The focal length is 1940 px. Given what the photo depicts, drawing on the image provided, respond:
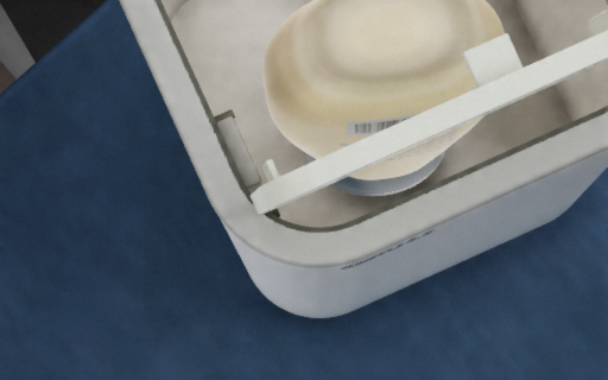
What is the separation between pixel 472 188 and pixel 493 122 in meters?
0.173

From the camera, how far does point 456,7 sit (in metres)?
0.545

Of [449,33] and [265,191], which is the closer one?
[265,191]

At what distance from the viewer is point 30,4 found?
1025 millimetres

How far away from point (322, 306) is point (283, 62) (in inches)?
4.57

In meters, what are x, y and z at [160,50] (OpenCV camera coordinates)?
(-0.040, -0.039, 0.537)

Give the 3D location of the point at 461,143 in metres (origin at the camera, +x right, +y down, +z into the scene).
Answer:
(0.057, -0.017, 0.698)

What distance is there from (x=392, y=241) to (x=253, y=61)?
19.2cm

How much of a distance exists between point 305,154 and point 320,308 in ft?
0.237

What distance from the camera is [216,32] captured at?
0.706 meters

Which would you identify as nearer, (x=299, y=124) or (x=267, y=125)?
(x=299, y=124)

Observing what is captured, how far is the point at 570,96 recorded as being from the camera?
2.262ft

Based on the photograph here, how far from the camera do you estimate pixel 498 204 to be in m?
0.553

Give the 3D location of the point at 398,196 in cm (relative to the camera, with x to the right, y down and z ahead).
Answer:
(3.4, 0.2, 69.4)

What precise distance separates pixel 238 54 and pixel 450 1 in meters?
0.172

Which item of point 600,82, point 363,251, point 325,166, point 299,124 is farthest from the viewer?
point 600,82

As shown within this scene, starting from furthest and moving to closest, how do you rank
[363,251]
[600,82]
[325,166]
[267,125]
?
[267,125] → [600,82] → [363,251] → [325,166]

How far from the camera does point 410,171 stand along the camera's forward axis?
662mm

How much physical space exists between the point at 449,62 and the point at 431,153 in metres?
0.092

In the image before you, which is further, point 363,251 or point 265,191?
point 363,251

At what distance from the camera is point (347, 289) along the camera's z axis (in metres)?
0.601

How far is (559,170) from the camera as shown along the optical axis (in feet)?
1.751

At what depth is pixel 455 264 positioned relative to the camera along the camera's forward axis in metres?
0.686
